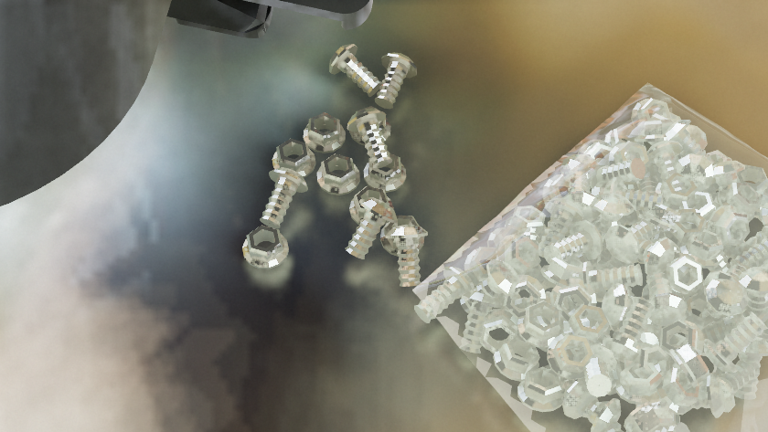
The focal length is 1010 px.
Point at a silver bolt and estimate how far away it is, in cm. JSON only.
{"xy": [402, 233], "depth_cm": 24.2}
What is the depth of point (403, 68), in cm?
27.7
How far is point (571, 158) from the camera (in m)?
0.263
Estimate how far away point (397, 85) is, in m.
0.276
